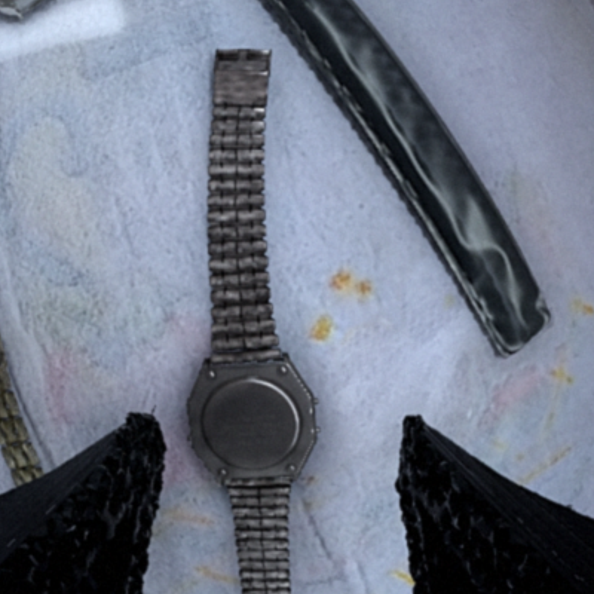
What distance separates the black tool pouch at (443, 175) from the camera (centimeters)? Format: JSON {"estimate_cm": 11.2}
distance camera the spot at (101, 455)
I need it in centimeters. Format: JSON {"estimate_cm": 6.8}
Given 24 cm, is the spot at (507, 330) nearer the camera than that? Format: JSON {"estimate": true}
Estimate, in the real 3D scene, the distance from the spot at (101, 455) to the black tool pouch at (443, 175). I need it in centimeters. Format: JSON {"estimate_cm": 10.5}
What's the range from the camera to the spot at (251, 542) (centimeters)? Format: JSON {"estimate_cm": 12.0}
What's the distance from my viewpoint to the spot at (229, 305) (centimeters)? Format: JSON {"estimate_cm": 11.7}
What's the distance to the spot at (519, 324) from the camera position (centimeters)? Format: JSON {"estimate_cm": 11.8}
